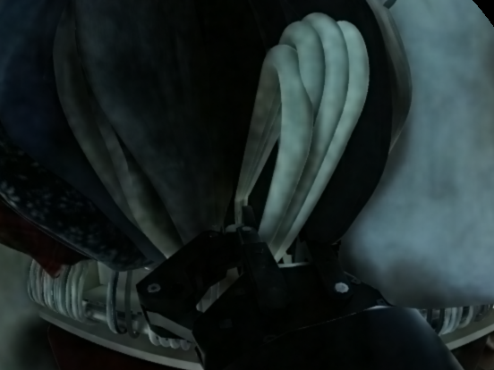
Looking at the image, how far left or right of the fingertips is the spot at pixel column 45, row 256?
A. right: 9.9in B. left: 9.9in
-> B
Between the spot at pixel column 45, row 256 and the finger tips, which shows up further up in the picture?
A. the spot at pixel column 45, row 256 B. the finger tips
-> B
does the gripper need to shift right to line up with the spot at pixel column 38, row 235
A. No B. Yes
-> A
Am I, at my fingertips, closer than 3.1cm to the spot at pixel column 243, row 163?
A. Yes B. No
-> B
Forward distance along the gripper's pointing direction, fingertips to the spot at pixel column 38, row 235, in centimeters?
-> 1.3cm
